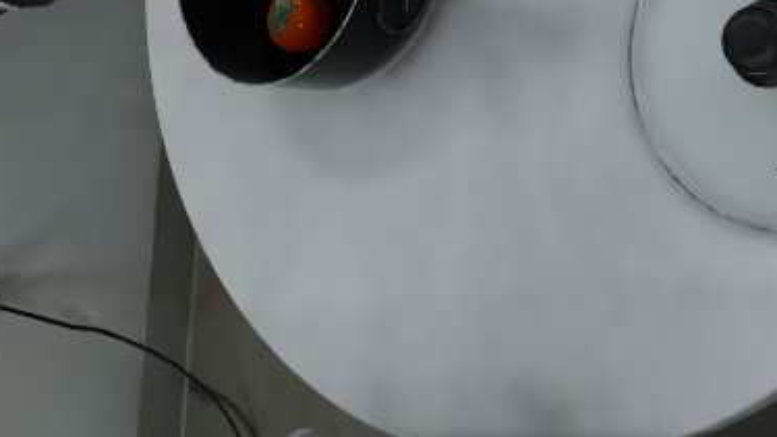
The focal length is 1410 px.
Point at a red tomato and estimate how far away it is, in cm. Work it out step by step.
Location: (307, 9)
Edge pixels: (267, 18), (331, 18)
Apparent size = 331 - 267 = 64 px
Actual size: about 5.7 cm
Distance = focal length * actual size / apparent size = 1410 * 5.7 / 64 = 125.6 cm
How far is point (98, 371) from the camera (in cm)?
233.7
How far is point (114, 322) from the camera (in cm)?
236.4
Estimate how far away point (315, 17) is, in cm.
122.2
